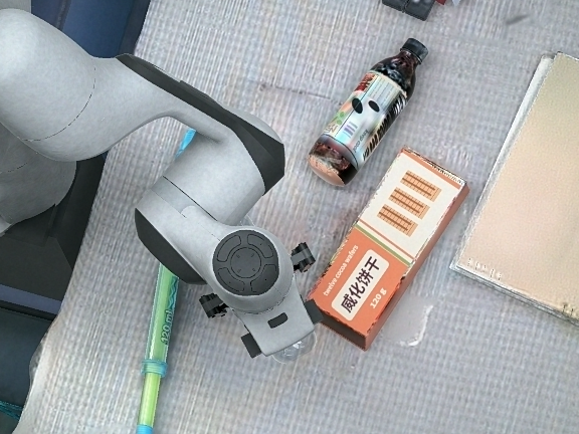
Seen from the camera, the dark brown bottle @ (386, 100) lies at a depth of 12 feet.
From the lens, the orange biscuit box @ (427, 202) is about 12 feet away.
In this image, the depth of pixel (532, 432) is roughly 12 feet.
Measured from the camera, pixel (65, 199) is 12 feet away.
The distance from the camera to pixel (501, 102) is 12 feet.
